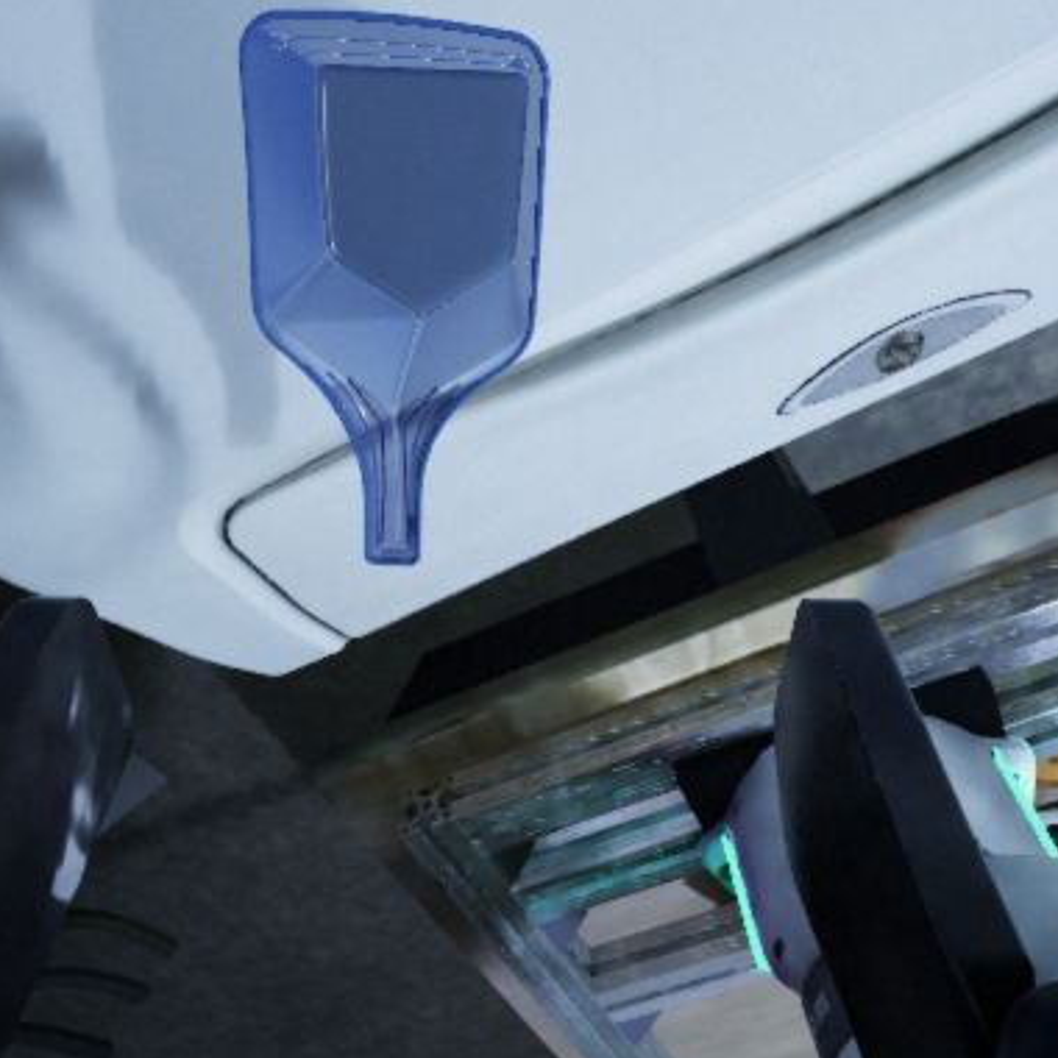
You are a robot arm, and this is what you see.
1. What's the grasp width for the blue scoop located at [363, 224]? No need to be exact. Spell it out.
seven centimetres
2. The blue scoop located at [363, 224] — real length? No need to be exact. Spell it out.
thirteen centimetres
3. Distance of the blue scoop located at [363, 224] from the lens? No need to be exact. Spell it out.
twenty-five centimetres
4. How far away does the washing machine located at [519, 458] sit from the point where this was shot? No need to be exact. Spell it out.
thirty-three centimetres
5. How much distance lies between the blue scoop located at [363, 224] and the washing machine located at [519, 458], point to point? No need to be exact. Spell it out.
eleven centimetres
